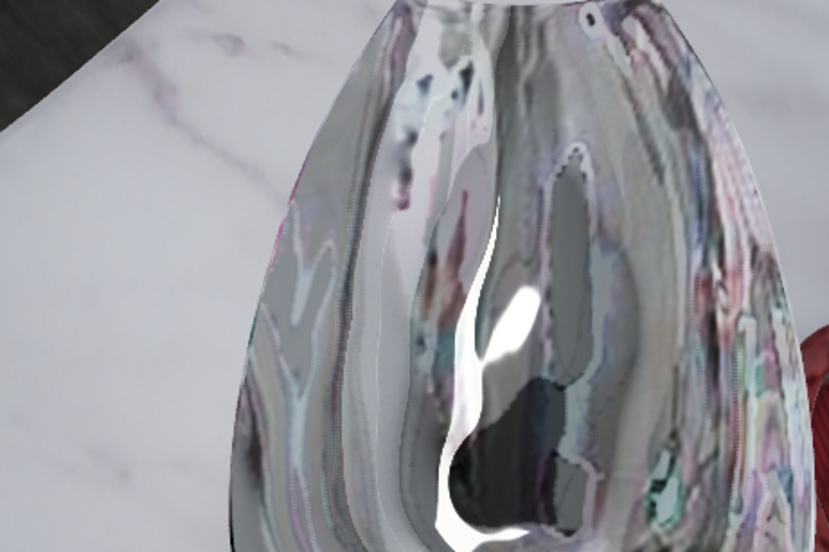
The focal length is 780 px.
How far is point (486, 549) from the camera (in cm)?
18.3
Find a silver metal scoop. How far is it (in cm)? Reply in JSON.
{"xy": [508, 328], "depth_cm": 19.0}
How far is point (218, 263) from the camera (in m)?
0.396
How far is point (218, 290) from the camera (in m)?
0.394
